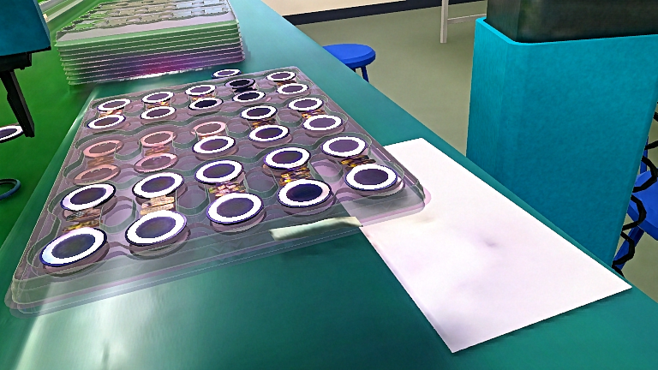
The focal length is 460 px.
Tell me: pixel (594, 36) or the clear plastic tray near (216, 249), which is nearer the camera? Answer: the clear plastic tray near (216, 249)
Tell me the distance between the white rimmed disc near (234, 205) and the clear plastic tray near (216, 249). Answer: 1.8 in
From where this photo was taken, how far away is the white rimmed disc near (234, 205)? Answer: 14.0 in
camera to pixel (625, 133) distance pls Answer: 17.0 in
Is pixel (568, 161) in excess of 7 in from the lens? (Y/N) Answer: Y
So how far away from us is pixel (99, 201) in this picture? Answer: 14.9 in
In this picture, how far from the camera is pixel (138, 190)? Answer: 15.3 in
